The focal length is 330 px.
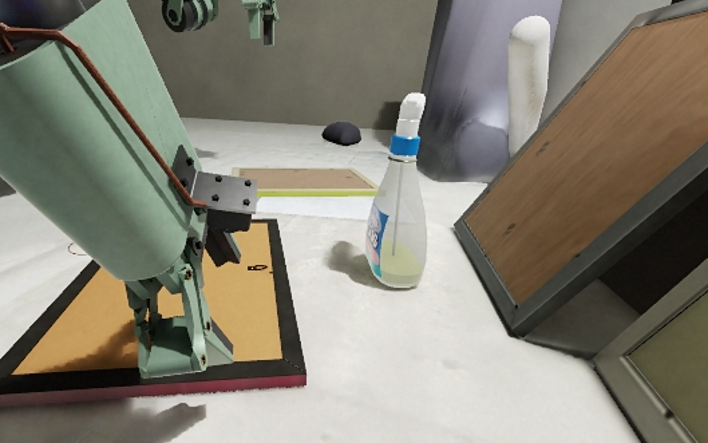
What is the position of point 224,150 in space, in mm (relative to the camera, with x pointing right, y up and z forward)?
(-507, 263, 1186)

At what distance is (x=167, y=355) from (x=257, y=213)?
48.0 cm

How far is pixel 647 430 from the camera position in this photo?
0.882 ft

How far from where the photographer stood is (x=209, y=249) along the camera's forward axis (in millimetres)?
249

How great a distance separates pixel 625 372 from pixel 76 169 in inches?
15.67

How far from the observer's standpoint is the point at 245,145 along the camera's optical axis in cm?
133.1

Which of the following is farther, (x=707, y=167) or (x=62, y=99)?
(x=707, y=167)

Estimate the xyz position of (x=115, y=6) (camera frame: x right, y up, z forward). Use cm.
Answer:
(-9.8, 8.7, 12.3)

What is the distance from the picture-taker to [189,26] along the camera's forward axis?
729 millimetres

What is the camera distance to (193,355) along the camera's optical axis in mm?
148

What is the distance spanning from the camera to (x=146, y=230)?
4.85 inches

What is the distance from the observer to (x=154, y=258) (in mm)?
131

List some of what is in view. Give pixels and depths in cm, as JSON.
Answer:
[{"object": "white sheet", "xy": [363, 204], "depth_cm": 72.4}, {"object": "spray bottle", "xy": [395, 204], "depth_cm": 39.2}]

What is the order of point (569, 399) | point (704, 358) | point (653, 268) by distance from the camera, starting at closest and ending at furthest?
point (704, 358), point (569, 399), point (653, 268)

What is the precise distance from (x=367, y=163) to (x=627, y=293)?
79.9 cm

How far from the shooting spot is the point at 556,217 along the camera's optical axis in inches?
16.36

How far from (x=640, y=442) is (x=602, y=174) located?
24.4 centimetres

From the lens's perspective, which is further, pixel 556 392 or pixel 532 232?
pixel 532 232
